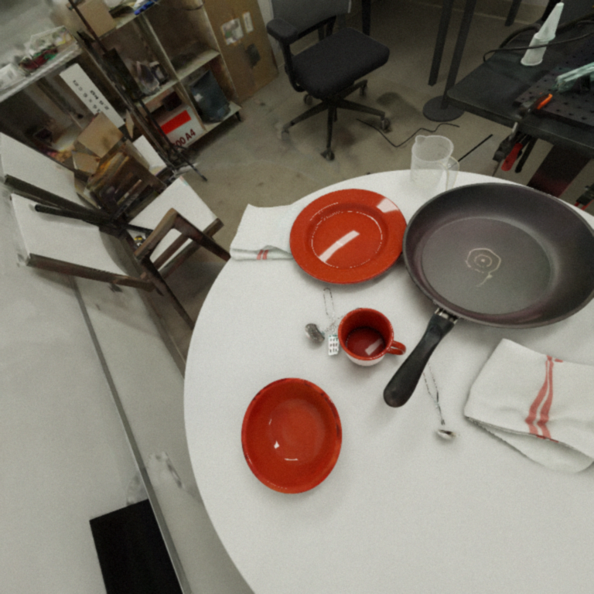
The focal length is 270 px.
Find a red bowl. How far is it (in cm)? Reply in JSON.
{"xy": [278, 433], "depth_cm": 48.7}
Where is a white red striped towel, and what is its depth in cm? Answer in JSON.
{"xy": [558, 435], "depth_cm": 37.6}
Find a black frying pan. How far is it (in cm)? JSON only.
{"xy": [527, 263], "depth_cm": 51.7}
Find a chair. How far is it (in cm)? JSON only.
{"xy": [83, 244], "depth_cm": 110.1}
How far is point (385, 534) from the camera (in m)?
0.401
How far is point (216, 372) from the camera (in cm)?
56.8
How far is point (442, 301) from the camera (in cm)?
51.8
